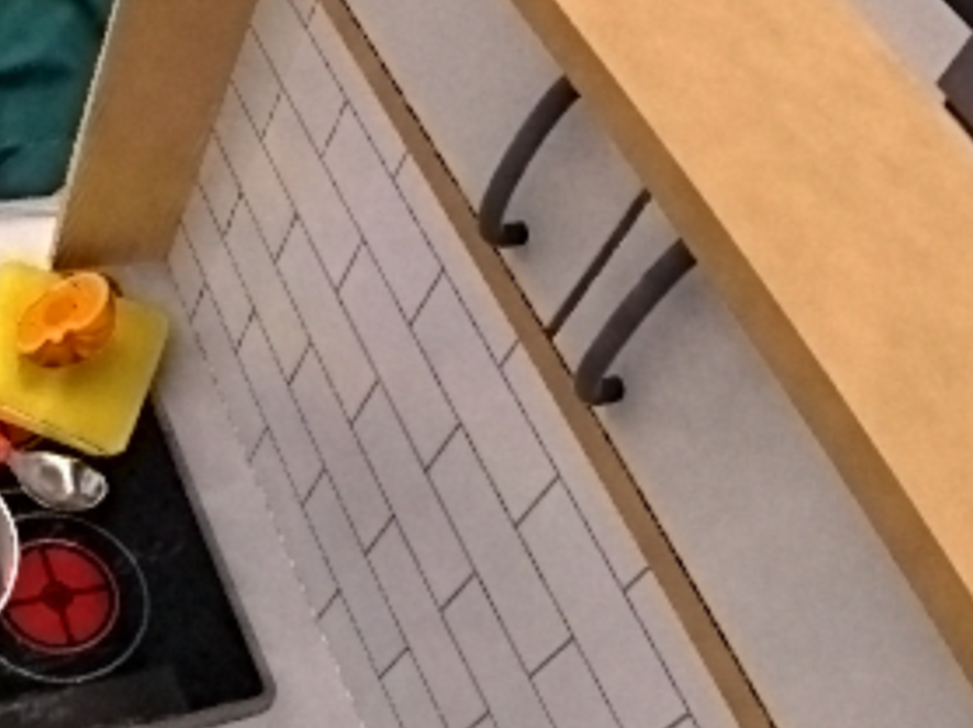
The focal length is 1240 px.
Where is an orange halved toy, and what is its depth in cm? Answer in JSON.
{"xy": [64, 334], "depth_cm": 62.3}
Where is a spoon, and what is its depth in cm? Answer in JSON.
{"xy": [64, 474], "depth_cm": 61.0}
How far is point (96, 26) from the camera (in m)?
1.552
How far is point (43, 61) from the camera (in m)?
1.451
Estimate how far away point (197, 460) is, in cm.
64.9
